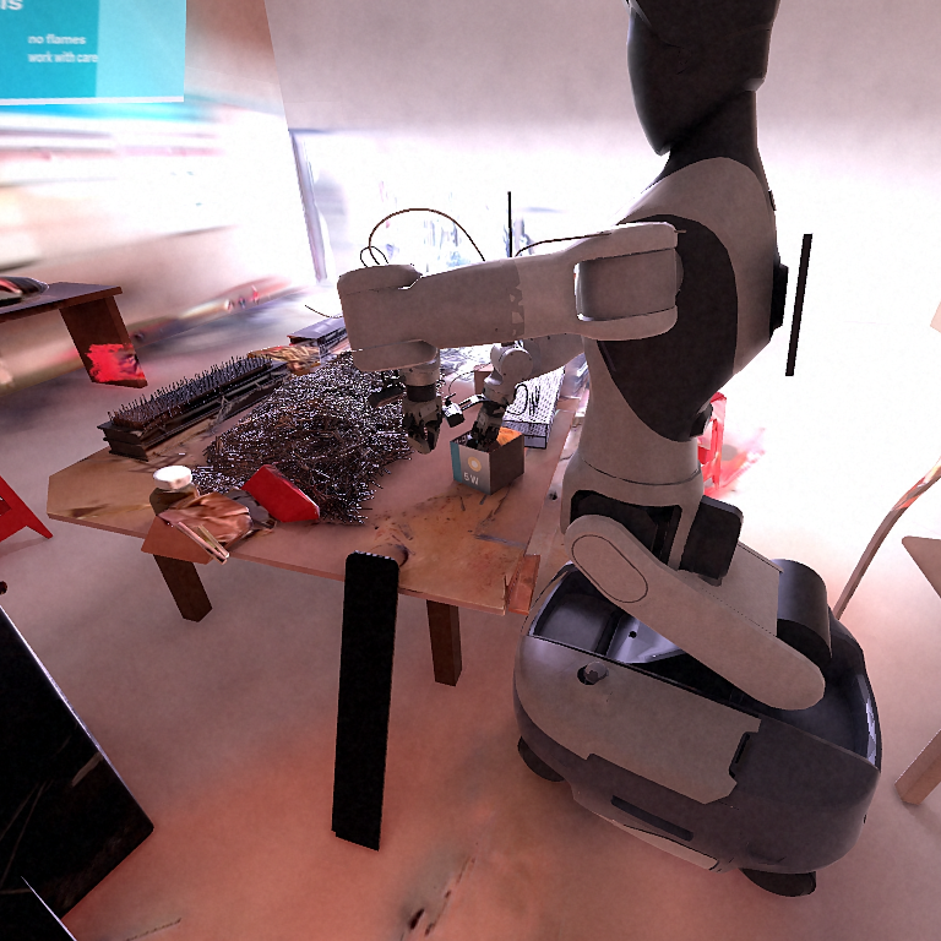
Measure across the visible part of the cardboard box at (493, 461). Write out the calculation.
True size ≈ 18.2 cm
Edges: (452, 464), (524, 459)
Size in pixels = √((524 - 452)² + (464 - 459)²) = 72 px
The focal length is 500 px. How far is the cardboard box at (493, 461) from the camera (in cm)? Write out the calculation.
Distance = focal length × true size / size in pixels = 500 × 18.2 / 72 = 126.4 cm
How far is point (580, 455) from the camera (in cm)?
92.9
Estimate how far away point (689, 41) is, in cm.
60.5
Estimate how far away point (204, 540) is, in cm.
101.3
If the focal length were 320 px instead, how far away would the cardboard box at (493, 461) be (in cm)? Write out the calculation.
Distance = focal length × true size / size in pixels = 320 × 18.2 / 72 = 80.9 cm
